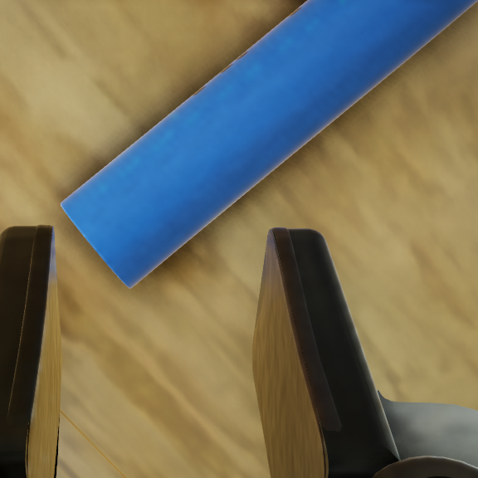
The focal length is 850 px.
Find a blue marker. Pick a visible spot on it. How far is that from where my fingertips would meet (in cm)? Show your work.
Where the fingertips would meet: at (154, 293), depth: about 10.7 cm
Blue marker: at (206, 138), depth: about 12.9 cm
Ahead = object depth - fingertip depth = 12.9 - 10.7 = 2.2 cm
Right of the fingertips: about 0.9 cm
Down from the fingertips: about -2.2 cm
Total distance = sqrt(ahead^2 + right^2 + down^2) = sqrt(2.2^2 + 0.9^2 + (-2.2)^2) = 3.2 cm
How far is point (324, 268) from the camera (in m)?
0.091
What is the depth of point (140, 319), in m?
0.151
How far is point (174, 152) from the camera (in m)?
0.129
